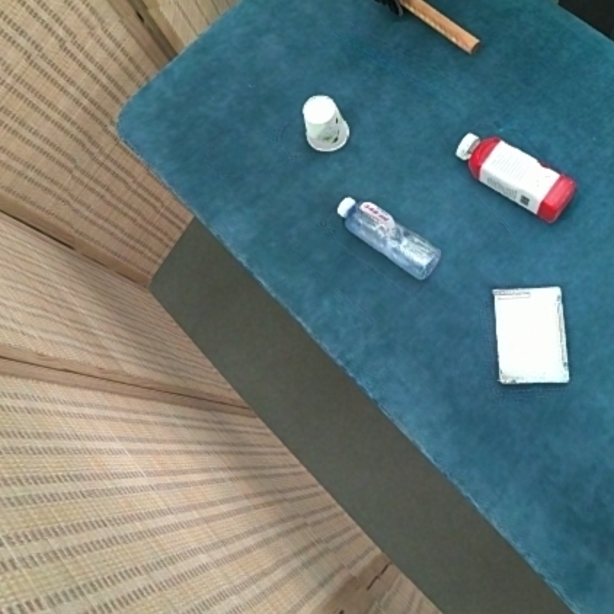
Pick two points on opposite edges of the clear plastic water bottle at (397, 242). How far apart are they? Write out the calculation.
True span ≈ 16.8 cm
Edge pixels: (347, 207), (433, 267)
Span in the image = √((433 - 347)² + (267 - 207)²) = 105 px
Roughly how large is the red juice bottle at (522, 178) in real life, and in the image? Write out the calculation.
True span ≈ 18.0 cm
Edge pixels: (468, 146), (566, 205)
Span in the image = √((566 - 468)² + (205 - 146)²) = 114 px
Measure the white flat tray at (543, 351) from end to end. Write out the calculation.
True span ≈ 14.3 cm
Edge pixels: (527, 288), (533, 382)
Span in the image = √((533 - 527)² + (382 - 288)²) = 94 px
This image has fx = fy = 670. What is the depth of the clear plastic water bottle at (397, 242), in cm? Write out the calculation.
Distance from the camera = focal length · true span / span in the image = 670 · 16.8 / 105 = 107.2 cm
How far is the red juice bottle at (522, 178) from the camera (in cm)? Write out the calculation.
Distance from the camera = focal length · true span / span in the image = 670 · 18.0 / 114 = 105.8 cm
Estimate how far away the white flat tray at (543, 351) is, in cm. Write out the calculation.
Distance from the camera = focal length · true span / span in the image = 670 · 14.3 / 94 = 101.9 cm
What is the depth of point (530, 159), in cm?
104.3
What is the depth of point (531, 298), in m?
1.034
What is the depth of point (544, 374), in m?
0.998
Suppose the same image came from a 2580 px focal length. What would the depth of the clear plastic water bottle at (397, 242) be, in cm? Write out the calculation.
Distance from the camera = focal length · true span / span in the image = 2580 · 16.8 / 105 = 412.8 cm
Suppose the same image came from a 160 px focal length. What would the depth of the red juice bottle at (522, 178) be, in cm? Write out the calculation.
Distance from the camera = focal length · true span / span in the image = 160 · 18.0 / 114 = 25.3 cm
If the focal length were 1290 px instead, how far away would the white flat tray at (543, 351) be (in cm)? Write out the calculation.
Distance from the camera = focal length · true span / span in the image = 1290 · 14.3 / 94 = 196.2 cm
